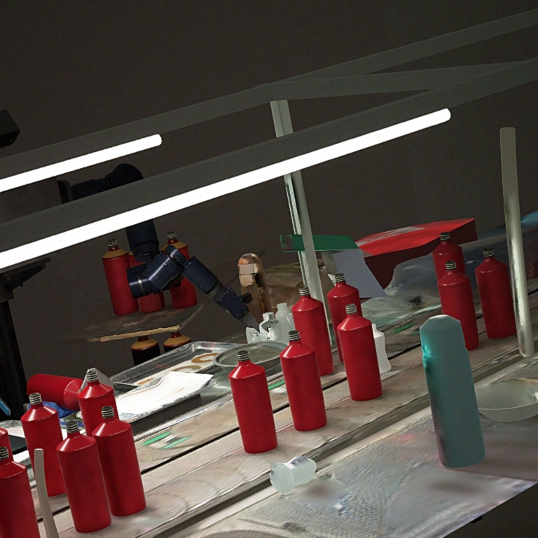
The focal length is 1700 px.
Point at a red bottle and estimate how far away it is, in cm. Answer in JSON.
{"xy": [295, 373], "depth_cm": 362.1}
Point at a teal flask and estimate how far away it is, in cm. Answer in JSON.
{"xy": [452, 380], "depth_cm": 324.1}
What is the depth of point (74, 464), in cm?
324.2
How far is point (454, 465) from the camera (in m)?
3.282
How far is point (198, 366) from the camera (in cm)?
440.1
